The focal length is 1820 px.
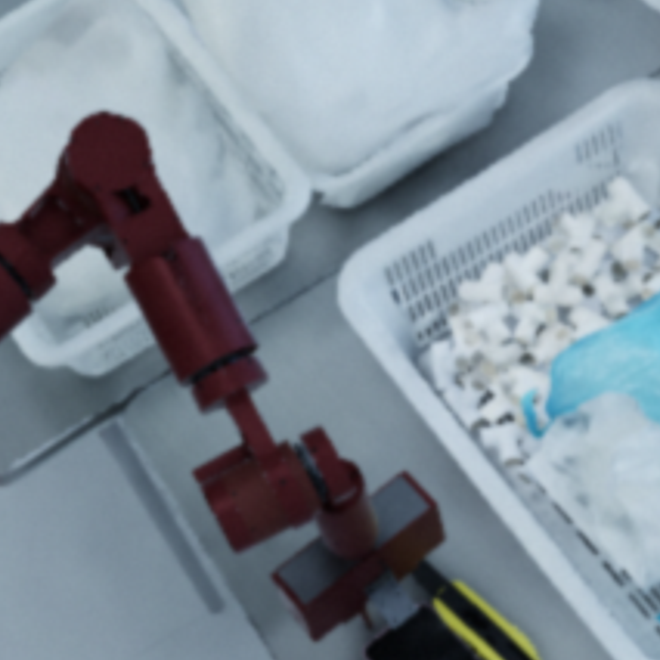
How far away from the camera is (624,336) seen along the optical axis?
147.5cm

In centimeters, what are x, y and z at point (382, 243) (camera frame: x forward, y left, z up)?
(162.3, -4.7, 7.6)

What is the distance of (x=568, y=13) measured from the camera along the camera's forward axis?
6.204 feet

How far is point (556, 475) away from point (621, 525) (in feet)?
0.240

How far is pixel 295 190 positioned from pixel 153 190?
33.9 cm

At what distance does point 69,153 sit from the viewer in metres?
1.365

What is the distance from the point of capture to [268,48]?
1756 millimetres

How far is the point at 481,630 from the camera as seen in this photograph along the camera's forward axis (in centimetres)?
155.8

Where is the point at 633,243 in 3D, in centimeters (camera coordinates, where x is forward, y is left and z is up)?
(167.5, -27.7, 7.9)

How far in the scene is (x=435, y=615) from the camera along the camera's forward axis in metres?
1.577

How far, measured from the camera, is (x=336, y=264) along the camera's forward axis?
1788 millimetres

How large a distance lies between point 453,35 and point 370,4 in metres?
0.086

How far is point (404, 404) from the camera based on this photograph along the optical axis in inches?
66.92

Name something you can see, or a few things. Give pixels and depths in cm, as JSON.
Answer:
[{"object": "white plastic bag", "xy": [376, 35], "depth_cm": 171.9}, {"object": "white basket", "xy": [388, 323], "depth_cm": 166.7}]
